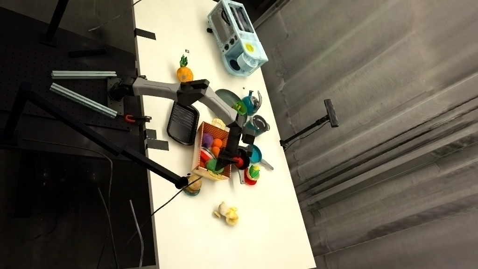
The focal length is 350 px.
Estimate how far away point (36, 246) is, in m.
1.802
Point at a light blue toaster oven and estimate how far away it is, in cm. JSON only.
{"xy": [225, 26], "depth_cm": 215.4}
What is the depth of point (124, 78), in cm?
150.2
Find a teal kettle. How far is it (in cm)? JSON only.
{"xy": [252, 109], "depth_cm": 208.7}
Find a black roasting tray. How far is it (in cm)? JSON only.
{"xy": [181, 124], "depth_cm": 175.6}
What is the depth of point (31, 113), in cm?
131.4
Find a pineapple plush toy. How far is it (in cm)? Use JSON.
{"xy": [182, 74], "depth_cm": 184.0}
